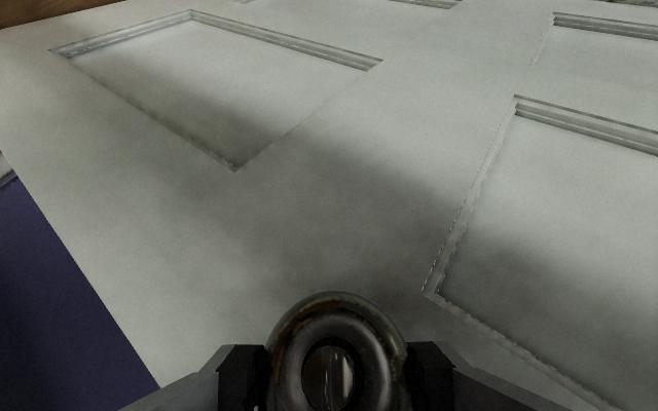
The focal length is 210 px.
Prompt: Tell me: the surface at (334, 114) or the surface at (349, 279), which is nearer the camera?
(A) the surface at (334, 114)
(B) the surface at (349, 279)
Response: (B)

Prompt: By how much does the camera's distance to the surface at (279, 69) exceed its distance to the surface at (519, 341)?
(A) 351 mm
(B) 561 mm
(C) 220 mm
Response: (C)

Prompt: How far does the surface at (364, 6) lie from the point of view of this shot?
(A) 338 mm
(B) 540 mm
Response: (B)

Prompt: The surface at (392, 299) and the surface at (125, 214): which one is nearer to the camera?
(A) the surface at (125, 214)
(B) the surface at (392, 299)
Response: (B)

